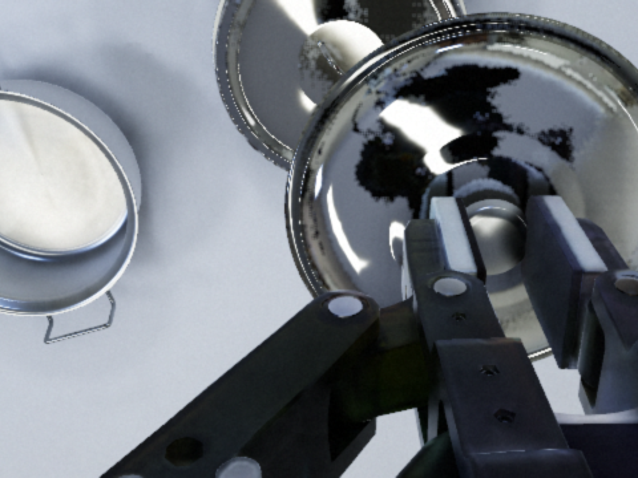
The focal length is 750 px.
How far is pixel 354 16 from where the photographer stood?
28.2 cm

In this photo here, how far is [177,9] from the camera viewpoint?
309 millimetres

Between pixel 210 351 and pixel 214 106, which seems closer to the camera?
pixel 214 106

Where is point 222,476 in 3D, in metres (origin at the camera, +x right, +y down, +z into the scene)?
(-0.011, 0.028, 0.089)

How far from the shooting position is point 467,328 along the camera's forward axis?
11.5 cm

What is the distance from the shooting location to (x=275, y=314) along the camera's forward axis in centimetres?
37.7

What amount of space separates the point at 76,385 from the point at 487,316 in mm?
324

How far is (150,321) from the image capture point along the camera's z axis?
37.9cm

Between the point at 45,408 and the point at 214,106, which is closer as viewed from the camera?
the point at 214,106

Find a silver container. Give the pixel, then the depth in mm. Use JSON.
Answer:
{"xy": [33, 242], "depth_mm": 357}

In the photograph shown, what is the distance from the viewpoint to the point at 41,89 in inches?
12.15

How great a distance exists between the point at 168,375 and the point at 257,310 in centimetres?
6.2

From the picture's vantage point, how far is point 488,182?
169 millimetres

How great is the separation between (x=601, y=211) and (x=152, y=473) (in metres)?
0.123

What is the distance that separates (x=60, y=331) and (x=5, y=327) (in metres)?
0.026

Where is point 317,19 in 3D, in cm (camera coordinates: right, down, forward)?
(-0.1, -8.2, 28.2)

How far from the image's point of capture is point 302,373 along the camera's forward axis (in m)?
0.107

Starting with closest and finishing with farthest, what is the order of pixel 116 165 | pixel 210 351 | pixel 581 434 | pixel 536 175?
pixel 581 434 → pixel 536 175 → pixel 116 165 → pixel 210 351
